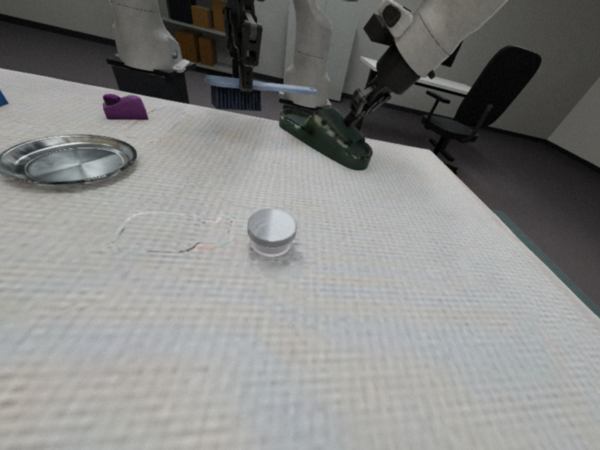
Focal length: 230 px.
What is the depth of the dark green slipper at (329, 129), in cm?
53.5
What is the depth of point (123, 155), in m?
0.378
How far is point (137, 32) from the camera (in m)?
0.648
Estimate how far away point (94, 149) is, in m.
0.374
